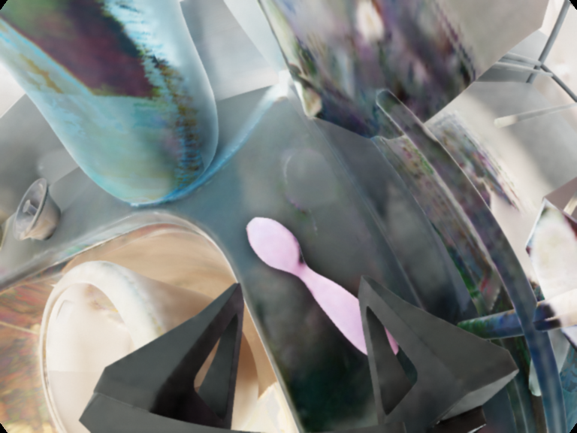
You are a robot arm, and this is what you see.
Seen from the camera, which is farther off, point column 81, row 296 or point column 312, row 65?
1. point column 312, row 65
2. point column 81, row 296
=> 2.
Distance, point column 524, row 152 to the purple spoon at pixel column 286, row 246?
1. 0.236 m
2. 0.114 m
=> 1.
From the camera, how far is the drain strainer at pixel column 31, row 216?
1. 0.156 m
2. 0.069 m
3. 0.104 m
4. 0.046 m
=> 1.
